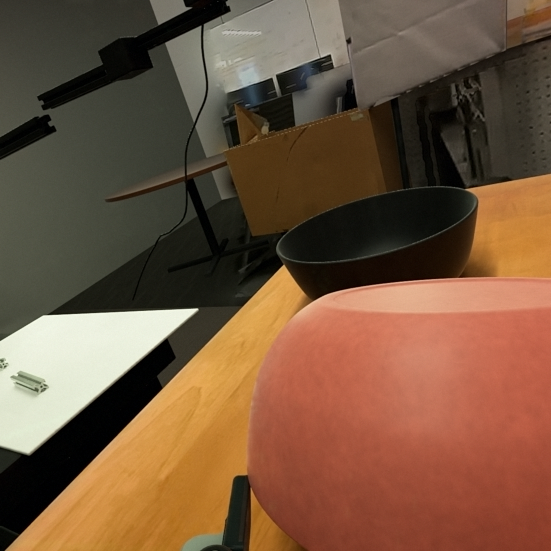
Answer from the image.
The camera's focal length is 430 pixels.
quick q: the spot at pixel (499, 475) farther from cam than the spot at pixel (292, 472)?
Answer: no
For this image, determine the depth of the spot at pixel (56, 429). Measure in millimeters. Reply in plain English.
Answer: Its depth is about 322 mm.
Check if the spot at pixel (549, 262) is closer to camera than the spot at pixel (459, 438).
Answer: no
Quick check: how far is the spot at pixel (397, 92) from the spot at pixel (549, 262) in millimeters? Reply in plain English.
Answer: ~1086 mm
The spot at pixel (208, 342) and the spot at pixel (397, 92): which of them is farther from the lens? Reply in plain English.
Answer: The spot at pixel (397, 92) is further.
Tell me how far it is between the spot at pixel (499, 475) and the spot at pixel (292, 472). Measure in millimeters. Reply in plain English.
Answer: Best guess: 55 mm.
